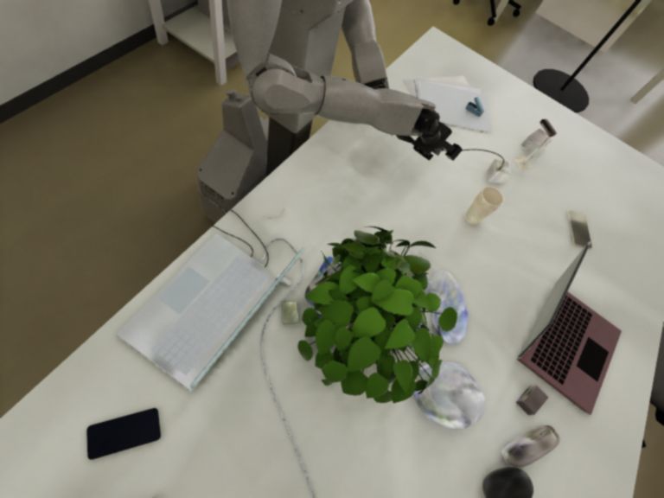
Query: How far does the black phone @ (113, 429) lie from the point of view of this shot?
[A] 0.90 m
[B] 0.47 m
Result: A
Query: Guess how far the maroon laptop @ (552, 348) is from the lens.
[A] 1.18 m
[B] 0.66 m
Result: A
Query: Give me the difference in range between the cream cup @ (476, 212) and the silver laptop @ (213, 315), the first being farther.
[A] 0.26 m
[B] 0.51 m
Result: A
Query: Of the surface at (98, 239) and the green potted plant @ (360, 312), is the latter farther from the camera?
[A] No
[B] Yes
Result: A
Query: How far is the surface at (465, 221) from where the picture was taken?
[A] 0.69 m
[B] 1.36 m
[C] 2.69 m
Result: B
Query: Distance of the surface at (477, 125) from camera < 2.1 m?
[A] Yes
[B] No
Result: A
